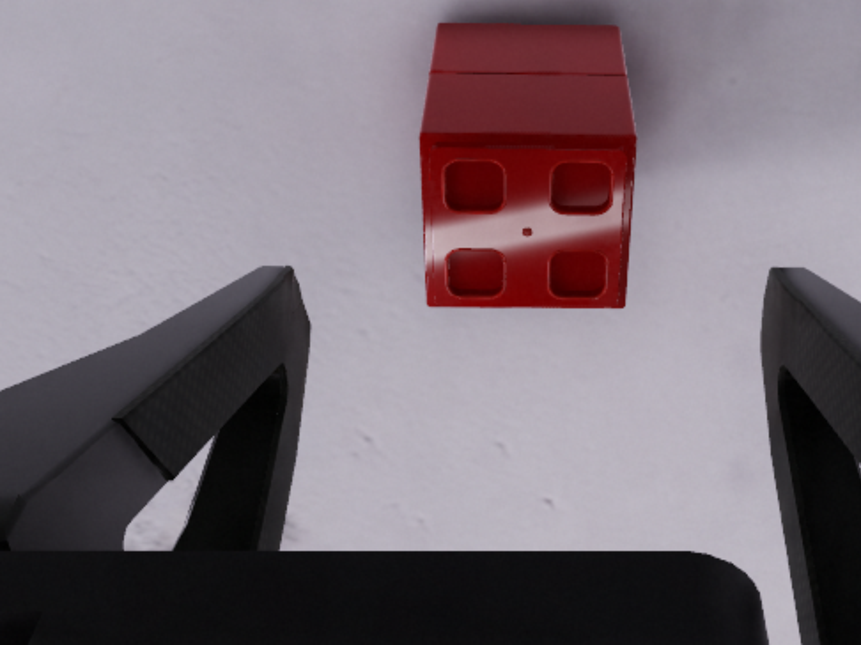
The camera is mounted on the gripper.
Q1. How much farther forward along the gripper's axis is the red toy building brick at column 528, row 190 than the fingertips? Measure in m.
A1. 0.020 m

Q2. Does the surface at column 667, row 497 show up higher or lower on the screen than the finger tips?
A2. Lower

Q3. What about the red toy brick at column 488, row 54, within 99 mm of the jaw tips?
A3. Yes

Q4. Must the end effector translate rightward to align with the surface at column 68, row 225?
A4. No

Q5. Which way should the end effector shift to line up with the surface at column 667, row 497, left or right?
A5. Right

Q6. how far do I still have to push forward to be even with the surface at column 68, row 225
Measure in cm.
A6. 6.0 cm

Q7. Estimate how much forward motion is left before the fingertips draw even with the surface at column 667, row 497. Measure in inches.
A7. 2.5 in

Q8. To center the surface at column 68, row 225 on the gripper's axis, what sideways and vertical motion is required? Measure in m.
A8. Left 0.088 m; down 0.024 m

